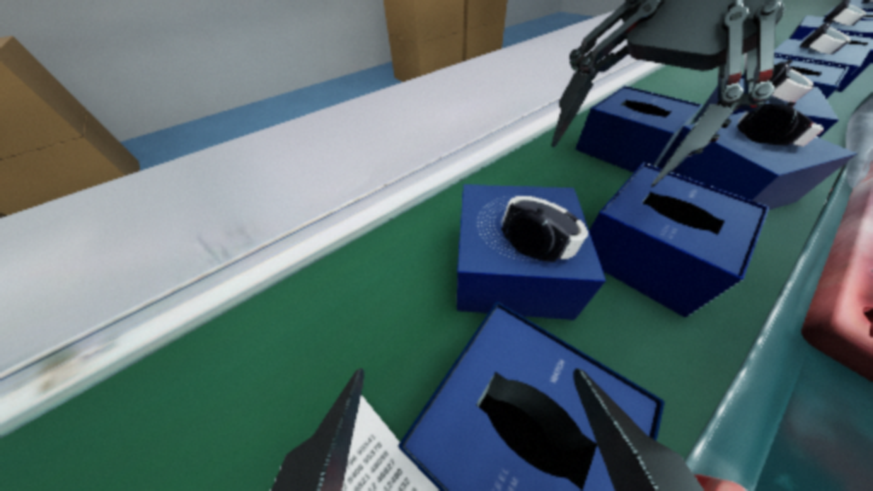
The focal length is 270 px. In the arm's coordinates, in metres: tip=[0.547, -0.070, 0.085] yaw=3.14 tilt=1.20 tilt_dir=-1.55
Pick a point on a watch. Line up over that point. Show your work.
Watch: pixel (558, 231)
Going straight down, the gripper lands at: (462, 398)
Error right in the image ≈ 0.082 m
Error up in the image ≈ 0.110 m
Image right, in the arm's axes = (cos(yaw), sin(yaw)) = (cos(3.14), sin(3.14)) = (-1.000, 0.002)
Image up, in the arm's axes = (-sin(yaw), cos(yaw)) = (-0.002, -1.000)
Move = error right · image right + error up · image up = 0.082 · (-1.000, 0.002) + 0.110 · (-0.002, -1.000) = (-0.082, -0.110) m
Target = tip + move = (0.547, -0.070) + (-0.082, -0.110) = (0.465, -0.180) m
Length of the move = √((-0.082)² + (-0.110)²) = 0.137 m
Already lined up (within 0.02 m)? 0.137 ≥ 0.02, so no
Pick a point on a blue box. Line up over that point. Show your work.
Blue box: pixel (641, 224)
Going straight down, the gripper lands at: (462, 398)
Error right in the image ≈ 0.190 m
Error up in the image ≈ 0.155 m
Image right, in the arm's axes = (cos(yaw), sin(yaw)) = (cos(3.14), sin(3.14)) = (-1.000, 0.002)
Image up, in the arm's axes = (-sin(yaw), cos(yaw)) = (-0.002, -1.000)
Move = error right · image right + error up · image up = 0.190 · (-1.000, 0.002) + 0.155 · (-0.002, -1.000) = (-0.190, -0.155) m
Target = tip + move = (0.547, -0.070) + (-0.190, -0.155) = (0.357, -0.225) m
Length of the move = √((-0.190)² + (-0.155)²) = 0.245 m
Already lined up (within 0.02 m)? 0.245 ≥ 0.02, so no
